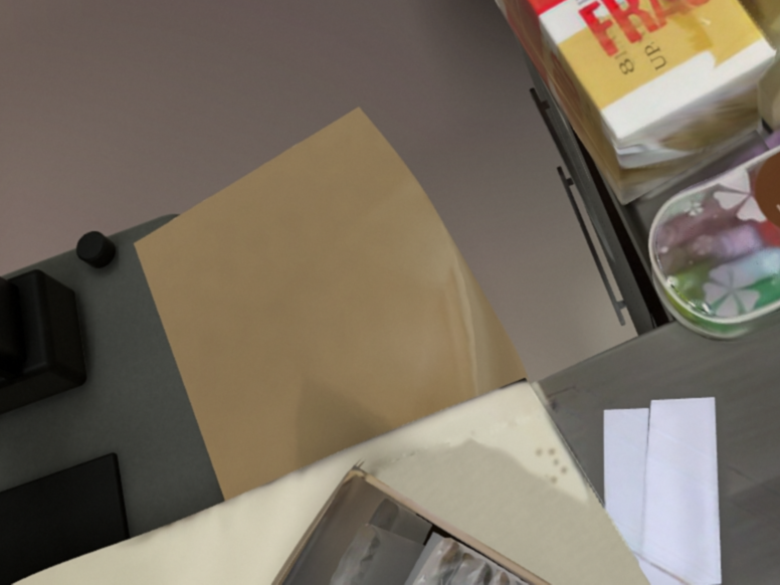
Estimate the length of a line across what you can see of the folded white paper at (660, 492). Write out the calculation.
Actual size ≈ 6.3 cm
Edge pixels: (604, 494), (717, 490)
Size in the image = sqrt((717 - 604)^2 + (494 - 490)^2) = 113 px
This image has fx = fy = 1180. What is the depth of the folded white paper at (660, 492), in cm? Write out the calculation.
Depth = focal length * actual size / size in the image = 1180 * 6.3 / 113 = 65.8 cm
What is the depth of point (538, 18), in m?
0.68
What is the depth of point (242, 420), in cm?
105.9
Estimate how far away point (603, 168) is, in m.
0.72
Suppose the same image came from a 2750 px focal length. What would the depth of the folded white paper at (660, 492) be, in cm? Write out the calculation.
Depth = focal length * actual size / size in the image = 2750 * 6.3 / 113 = 153.3 cm
